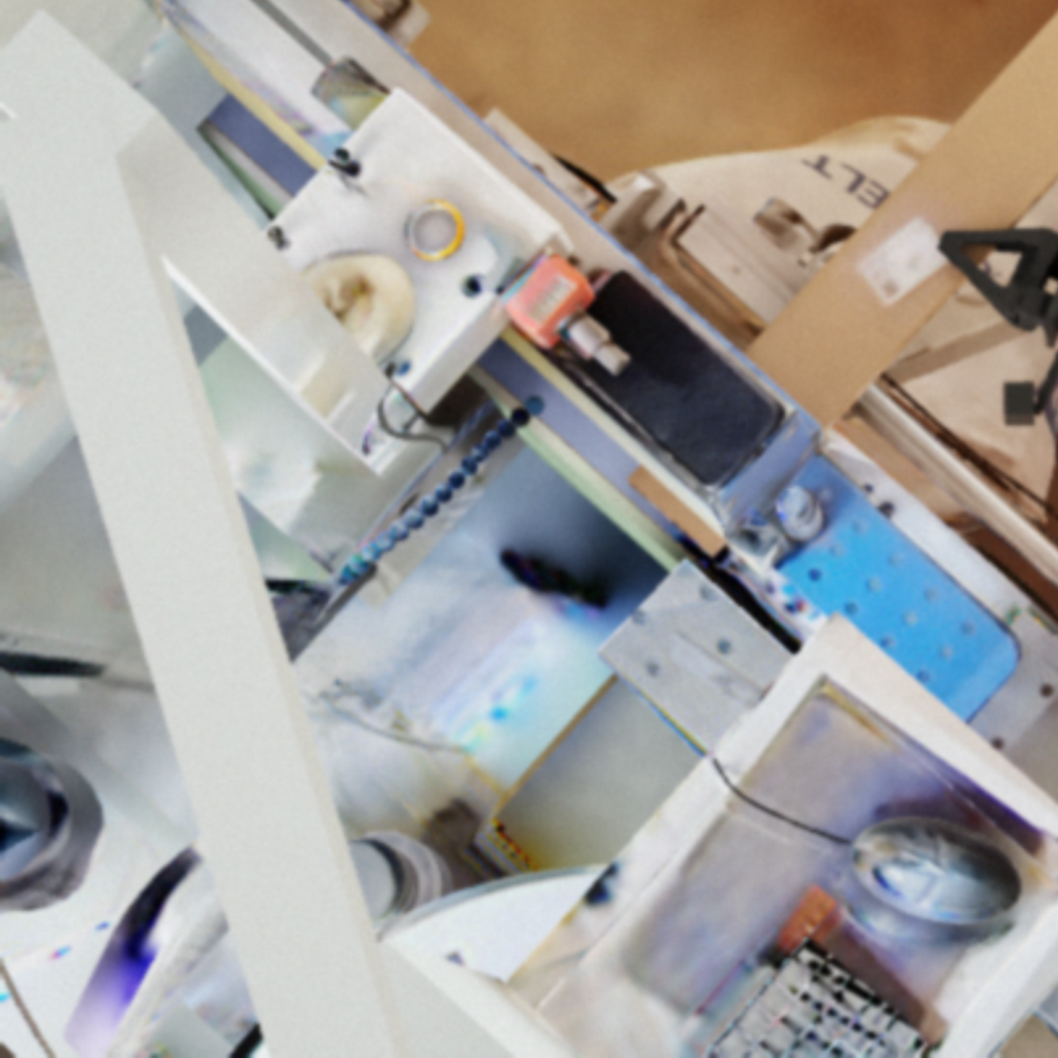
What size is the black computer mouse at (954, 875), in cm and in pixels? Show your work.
Real span ≈ 11.0 cm
Endpoints: (853, 842), (1018, 897)
Apparent span = √((1018 - 853)² + (897 - 842)²) = 174 px
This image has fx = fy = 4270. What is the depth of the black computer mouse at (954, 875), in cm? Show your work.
Distance = focal length · real span / apparent span = 4270 · 11.0 / 174 = 269.9 cm
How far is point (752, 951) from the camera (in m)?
2.706
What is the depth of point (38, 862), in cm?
309.3
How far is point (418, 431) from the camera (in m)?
2.862
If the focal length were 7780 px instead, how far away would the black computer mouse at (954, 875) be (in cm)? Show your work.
Distance = focal length · real span / apparent span = 7780 · 11.0 / 174 = 491.8 cm
